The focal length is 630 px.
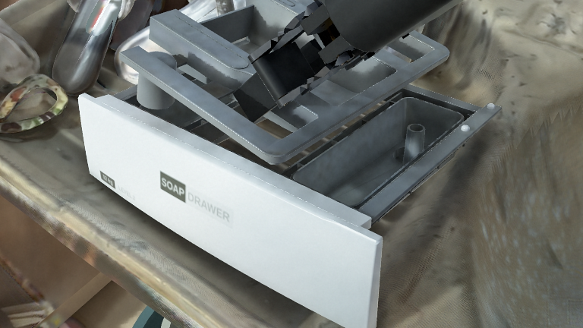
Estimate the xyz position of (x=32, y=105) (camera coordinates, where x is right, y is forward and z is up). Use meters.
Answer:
(-0.238, 0.577, 0.053)

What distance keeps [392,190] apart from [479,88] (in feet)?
0.79

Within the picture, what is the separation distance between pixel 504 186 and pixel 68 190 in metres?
0.34

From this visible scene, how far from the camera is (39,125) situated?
1.823 feet

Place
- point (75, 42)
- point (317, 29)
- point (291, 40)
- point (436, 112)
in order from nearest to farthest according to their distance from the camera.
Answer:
point (317, 29), point (291, 40), point (436, 112), point (75, 42)

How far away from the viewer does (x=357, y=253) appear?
0.35 m

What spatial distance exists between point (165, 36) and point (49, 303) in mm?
940

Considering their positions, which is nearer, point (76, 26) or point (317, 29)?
point (317, 29)

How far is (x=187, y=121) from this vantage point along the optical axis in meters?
0.53

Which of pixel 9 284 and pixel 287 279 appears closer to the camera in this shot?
pixel 287 279

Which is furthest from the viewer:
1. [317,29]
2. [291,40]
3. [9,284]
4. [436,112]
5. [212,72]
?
[9,284]

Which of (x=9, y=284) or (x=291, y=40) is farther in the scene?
(x=9, y=284)

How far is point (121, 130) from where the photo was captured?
45.9 cm

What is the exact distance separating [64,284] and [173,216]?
88.8 cm

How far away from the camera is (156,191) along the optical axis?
45.3 cm

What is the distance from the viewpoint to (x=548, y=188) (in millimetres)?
531

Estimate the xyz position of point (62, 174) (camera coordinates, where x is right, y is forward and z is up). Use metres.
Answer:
(-0.187, 0.514, -0.008)

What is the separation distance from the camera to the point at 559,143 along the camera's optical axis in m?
0.52

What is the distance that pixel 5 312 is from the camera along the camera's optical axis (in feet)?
3.70

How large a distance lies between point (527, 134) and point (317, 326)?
0.23 metres

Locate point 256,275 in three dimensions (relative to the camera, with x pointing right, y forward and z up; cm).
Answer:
(-2.3, 41.1, -7.3)

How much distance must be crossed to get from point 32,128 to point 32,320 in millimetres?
777

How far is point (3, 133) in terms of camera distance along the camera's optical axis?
538mm
